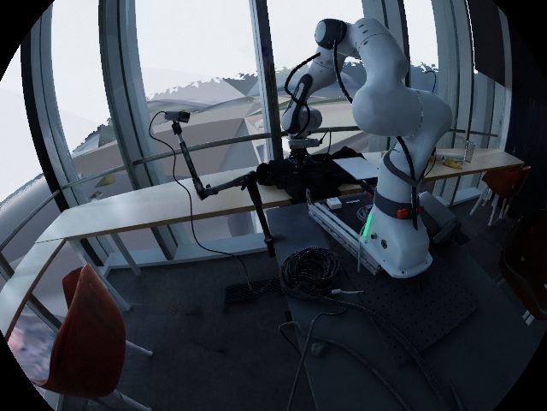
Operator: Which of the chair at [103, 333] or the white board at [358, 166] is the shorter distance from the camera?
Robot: the chair
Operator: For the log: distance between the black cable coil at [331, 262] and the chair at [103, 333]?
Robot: around 0.834 meters
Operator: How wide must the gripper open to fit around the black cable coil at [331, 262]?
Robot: around 0.152 meters
